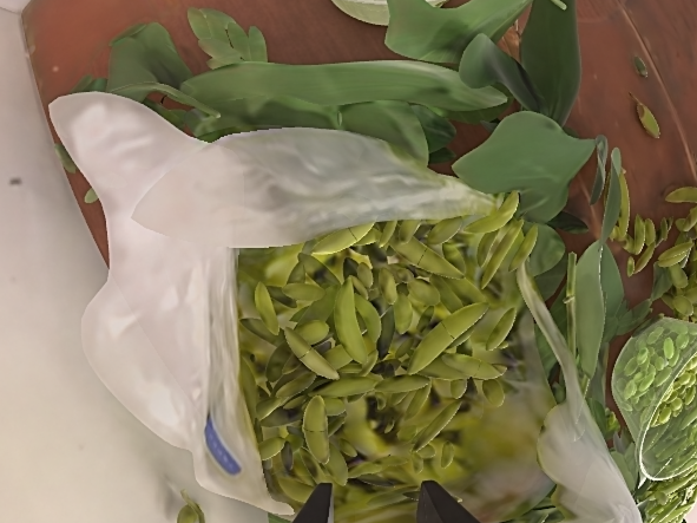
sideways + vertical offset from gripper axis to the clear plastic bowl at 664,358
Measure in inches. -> right: 7.2 inches and down: 0.9 inches
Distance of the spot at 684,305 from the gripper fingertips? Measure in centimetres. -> about 24.2 centimetres
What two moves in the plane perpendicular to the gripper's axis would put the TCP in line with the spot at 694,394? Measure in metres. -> right: 0.255 metres and down: 0.071 metres
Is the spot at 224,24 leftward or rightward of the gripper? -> left
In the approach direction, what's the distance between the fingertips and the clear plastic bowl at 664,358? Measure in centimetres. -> about 8.3 centimetres
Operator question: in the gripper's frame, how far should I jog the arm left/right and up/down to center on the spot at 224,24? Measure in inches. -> left: 3.3 inches and up: 6.9 inches
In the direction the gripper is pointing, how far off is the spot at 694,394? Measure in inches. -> about 3.8 inches
